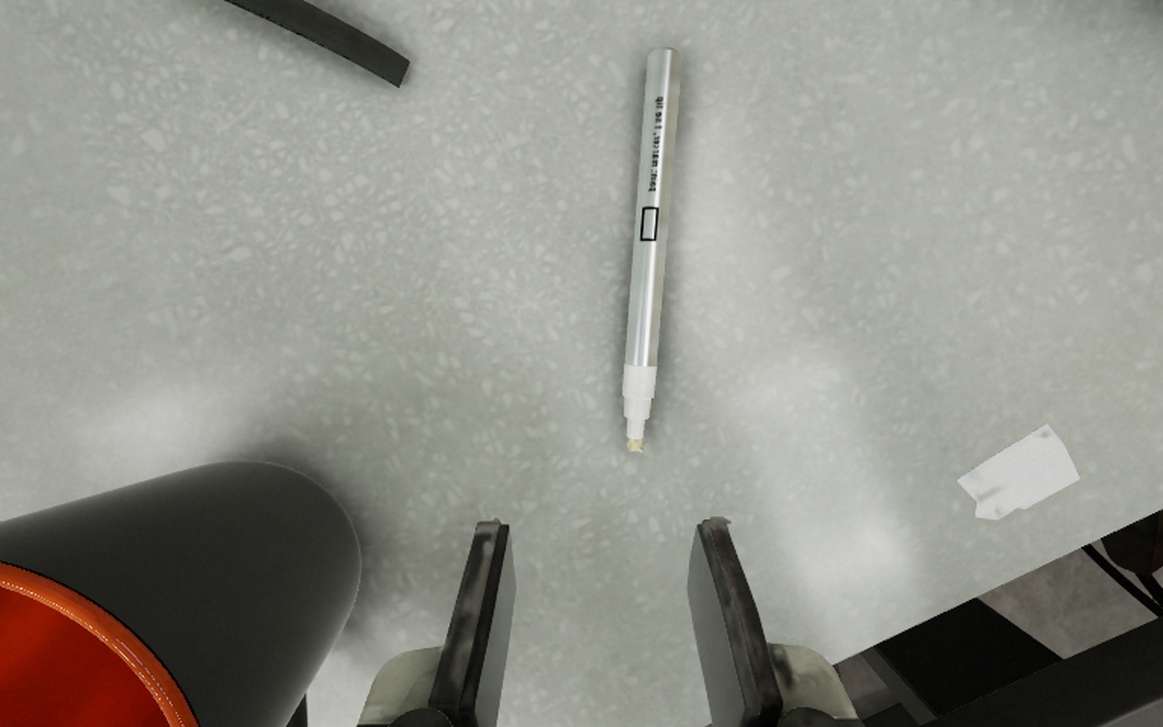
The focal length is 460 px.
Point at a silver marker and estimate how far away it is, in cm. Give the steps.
Pixel: (641, 358)
Endpoints: (632, 451), (665, 47)
Size in pixels = √((665 - 632)² + (451 - 47)²) = 405 px
Physical size ≈ 12.7 cm
Distance = focal length · physical size / size in pixels = 460 · 12.7 / 405 = 14.4 cm
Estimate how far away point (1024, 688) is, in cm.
17.7
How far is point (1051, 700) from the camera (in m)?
0.169
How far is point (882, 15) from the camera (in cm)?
15.1
